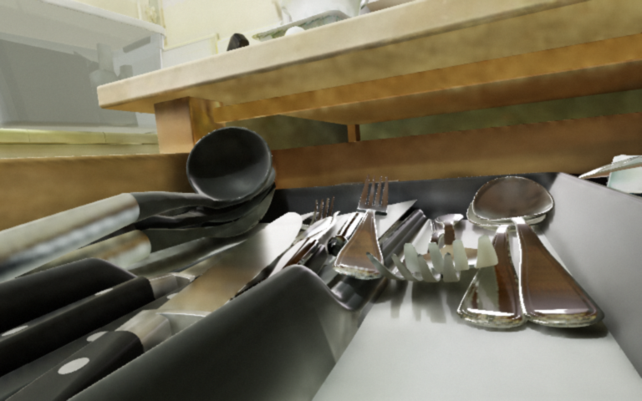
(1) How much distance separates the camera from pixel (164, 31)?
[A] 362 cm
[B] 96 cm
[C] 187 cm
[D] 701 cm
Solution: [B] 96 cm
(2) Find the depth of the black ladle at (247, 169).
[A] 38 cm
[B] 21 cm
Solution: [A] 38 cm
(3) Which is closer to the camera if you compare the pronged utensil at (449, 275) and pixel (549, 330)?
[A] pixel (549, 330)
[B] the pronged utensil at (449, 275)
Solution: [A] pixel (549, 330)
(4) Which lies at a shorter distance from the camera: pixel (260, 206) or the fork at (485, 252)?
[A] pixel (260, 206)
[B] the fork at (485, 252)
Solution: [B] the fork at (485, 252)
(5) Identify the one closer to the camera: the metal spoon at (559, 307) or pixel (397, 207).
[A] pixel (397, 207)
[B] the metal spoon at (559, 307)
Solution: [B] the metal spoon at (559, 307)
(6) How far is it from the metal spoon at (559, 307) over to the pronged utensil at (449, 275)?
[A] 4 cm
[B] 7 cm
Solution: [A] 4 cm
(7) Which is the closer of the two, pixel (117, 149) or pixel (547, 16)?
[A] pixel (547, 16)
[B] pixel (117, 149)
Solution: [A] pixel (547, 16)
